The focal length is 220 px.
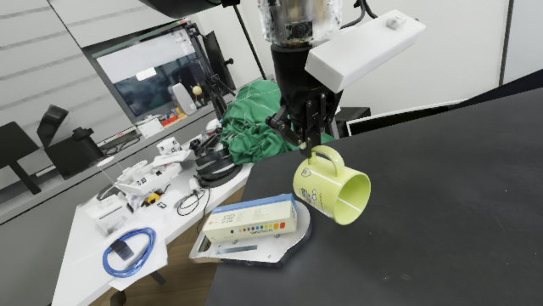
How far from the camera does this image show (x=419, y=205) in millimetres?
428

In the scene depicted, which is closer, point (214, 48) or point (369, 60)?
point (369, 60)

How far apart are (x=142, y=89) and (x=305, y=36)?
6.622 feet

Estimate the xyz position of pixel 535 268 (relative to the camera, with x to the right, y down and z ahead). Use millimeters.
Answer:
(348, 151, 290)

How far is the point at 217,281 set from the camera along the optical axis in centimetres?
44.3

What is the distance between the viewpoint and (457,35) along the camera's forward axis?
1071mm

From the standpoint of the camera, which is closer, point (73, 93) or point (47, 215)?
point (47, 215)

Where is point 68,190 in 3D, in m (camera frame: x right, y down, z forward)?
(-1.307, 0.243, 1.417)

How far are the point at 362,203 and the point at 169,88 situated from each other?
2.030 metres

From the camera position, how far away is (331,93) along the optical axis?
0.322 meters

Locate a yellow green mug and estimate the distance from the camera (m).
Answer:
(324, 187), 0.329 m

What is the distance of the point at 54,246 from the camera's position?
4.669 ft

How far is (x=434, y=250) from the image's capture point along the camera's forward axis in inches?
13.82

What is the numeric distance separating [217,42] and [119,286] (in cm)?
190.4

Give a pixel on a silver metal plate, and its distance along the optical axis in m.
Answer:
(250,250), 0.454 m

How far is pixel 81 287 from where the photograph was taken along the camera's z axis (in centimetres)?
60.7

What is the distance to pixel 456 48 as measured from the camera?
43.31 inches

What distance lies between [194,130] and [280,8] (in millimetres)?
1767

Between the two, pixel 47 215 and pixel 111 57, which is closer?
pixel 47 215
